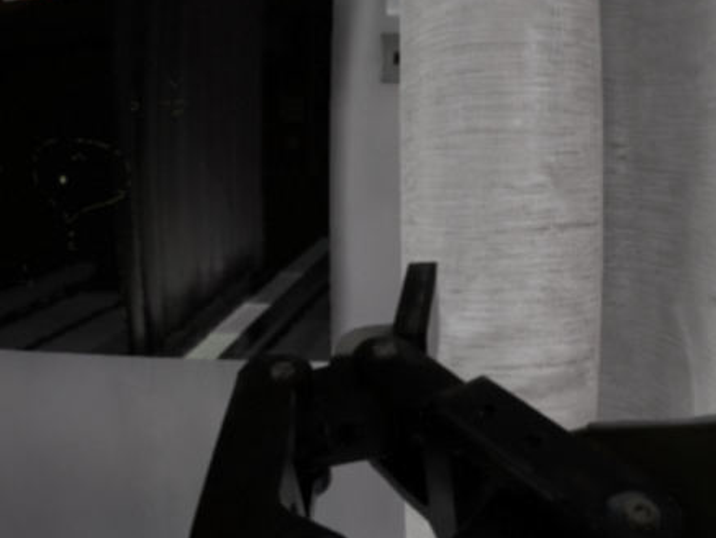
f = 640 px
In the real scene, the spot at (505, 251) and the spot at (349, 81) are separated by 1.20 meters, point to point.
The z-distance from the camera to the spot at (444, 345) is 0.25 meters.
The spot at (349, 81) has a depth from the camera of 1.36 meters.
